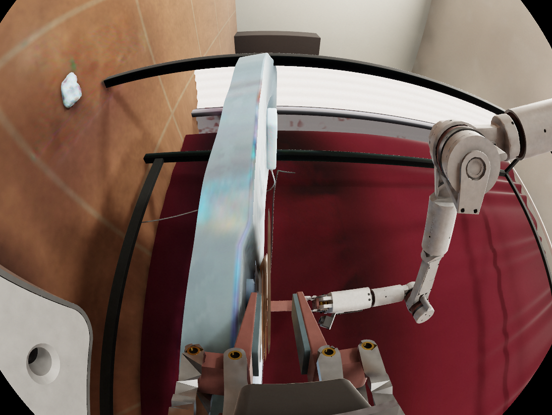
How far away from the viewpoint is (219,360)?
7.8 centimetres

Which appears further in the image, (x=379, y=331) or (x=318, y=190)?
(x=318, y=190)

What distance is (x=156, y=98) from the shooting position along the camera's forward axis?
71.3cm

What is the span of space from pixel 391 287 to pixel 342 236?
38.6 cm

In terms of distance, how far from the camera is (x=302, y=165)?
3.140ft

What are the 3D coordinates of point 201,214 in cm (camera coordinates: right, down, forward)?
(-6.3, 0.6, 18.0)

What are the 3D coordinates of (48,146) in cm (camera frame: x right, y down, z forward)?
(-46.5, -11.7, 26.3)

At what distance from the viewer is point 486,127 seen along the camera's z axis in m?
0.163

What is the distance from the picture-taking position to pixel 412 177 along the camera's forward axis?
0.955 m

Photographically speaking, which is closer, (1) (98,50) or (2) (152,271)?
(1) (98,50)

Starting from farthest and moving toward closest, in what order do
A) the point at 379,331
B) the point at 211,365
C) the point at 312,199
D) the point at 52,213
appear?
the point at 312,199 > the point at 379,331 > the point at 52,213 > the point at 211,365

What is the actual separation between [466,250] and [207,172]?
116.6 cm

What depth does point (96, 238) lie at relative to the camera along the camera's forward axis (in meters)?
0.444

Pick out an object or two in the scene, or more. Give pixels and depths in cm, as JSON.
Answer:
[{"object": "white power bank", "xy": [270, 115], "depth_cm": 46.6}, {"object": "white tissue", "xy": [67, 86], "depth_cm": 26.4}, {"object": "tan envelope", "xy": [268, 347], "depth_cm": 12.7}]

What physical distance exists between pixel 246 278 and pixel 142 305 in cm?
71.5

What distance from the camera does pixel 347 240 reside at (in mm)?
795

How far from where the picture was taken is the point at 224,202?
0.594 ft

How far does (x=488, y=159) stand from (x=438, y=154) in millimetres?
63
